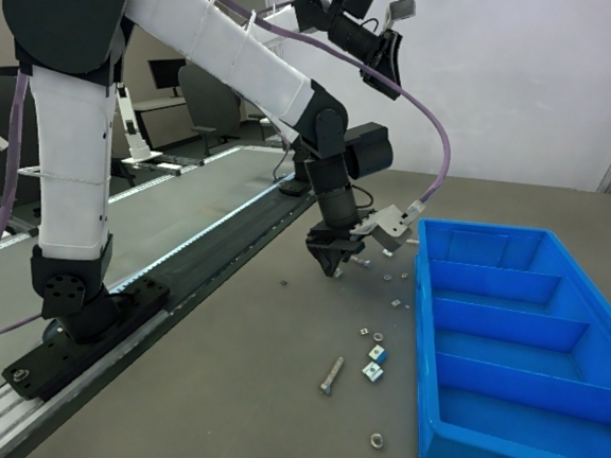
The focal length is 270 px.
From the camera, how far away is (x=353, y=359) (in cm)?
36.2

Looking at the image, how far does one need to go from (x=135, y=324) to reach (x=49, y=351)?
0.321 feet

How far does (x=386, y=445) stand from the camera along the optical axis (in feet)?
0.920

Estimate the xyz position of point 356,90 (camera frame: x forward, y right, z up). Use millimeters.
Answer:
(944, 182, 478)

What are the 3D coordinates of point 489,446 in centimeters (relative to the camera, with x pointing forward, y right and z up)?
(20.4, 14.0, -16.5)

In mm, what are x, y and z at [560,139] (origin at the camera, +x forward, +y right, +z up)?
(734, 700, 245)

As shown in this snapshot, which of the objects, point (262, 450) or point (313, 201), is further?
point (313, 201)

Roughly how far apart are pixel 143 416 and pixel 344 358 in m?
0.248

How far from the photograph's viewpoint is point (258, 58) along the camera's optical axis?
0.288 m

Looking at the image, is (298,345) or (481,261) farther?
(481,261)

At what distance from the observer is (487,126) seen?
804 millimetres

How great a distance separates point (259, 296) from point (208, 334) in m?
0.099

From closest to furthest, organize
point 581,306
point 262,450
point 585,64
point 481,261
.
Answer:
point 262,450
point 581,306
point 481,261
point 585,64

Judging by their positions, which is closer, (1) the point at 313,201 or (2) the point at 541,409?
(2) the point at 541,409

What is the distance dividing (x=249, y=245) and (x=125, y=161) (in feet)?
2.777

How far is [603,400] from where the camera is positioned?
258 mm

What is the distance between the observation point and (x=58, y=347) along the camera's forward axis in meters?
0.379

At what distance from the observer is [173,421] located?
31.8 cm

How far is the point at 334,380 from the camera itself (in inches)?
13.47

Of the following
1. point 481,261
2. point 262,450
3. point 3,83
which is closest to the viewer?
point 262,450

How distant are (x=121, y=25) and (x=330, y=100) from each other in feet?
0.749

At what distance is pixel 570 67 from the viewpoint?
66.1 cm
